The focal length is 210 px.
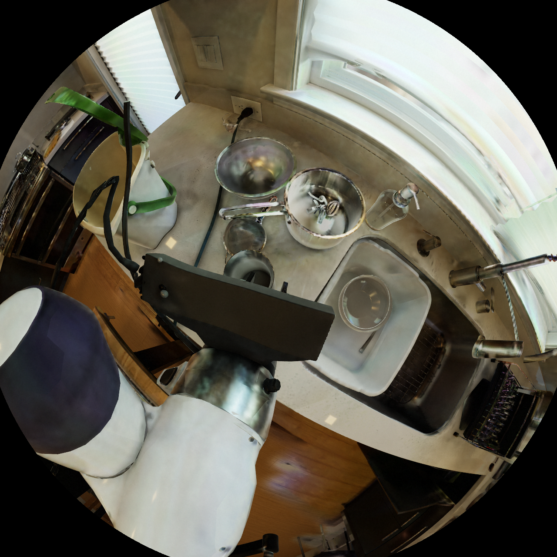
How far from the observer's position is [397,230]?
500mm

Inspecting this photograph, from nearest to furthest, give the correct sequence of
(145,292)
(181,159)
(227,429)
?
(227,429), (145,292), (181,159)

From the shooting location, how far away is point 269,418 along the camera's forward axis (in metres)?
0.134

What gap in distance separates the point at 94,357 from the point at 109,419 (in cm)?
3.6

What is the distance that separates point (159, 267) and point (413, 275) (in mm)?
609

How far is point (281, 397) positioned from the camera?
429 millimetres

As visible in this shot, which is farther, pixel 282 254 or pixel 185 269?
pixel 282 254

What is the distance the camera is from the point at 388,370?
504mm

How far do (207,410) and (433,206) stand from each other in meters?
0.618

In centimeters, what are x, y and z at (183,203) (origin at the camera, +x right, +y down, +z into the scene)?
(-26.1, -20.7, 49.9)

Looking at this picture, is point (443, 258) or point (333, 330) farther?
point (333, 330)

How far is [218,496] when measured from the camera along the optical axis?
64 millimetres

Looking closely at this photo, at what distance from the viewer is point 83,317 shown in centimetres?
7.1

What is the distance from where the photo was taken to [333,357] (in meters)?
0.658

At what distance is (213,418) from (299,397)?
1.278 feet

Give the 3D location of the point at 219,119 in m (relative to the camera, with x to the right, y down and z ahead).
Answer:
(-0.209, -0.558, 0.554)

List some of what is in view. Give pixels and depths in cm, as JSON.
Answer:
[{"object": "steel bowl", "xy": [258, 176], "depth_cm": 51.1}, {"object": "dish rack", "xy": [471, 408], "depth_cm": 40.3}]

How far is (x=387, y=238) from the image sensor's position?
0.495 m
